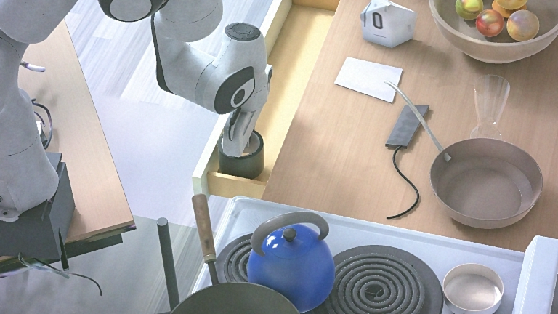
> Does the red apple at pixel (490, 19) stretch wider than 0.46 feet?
No.
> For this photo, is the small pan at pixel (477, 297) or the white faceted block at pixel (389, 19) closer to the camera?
The small pan.
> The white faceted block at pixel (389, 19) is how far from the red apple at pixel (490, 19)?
Around 0.7 feet.
